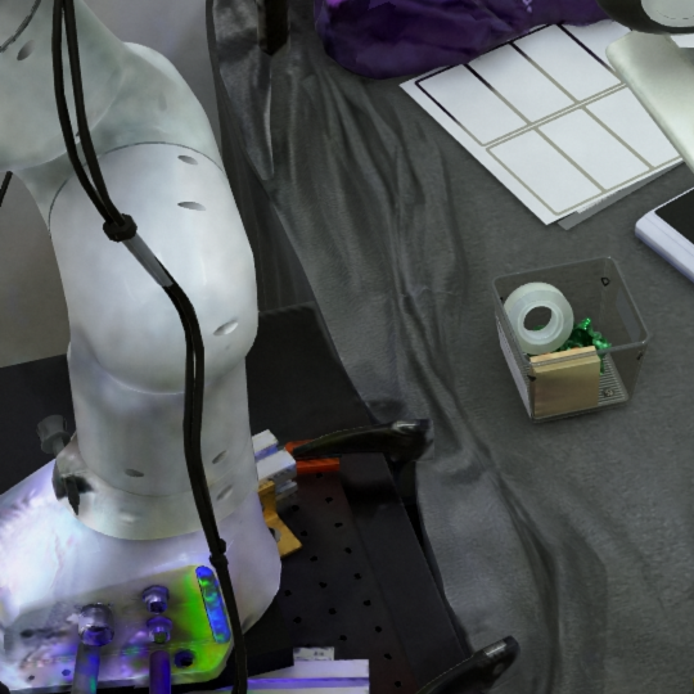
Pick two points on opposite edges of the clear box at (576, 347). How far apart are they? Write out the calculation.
Real size ≈ 11.7 cm
Edges: (559, 263), (589, 412)
Apparent size = √((589 - 559)² + (412 - 263)²) = 152 px
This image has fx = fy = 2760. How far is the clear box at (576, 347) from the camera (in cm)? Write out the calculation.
Distance from the camera = focal length · real size / apparent size = 2760 · 11.7 / 152 = 212.4 cm
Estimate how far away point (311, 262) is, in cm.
221.7
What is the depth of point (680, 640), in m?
1.958
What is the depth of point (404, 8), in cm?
235.2
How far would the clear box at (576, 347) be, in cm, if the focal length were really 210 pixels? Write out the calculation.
Distance from the camera = focal length · real size / apparent size = 210 · 11.7 / 152 = 16.2 cm
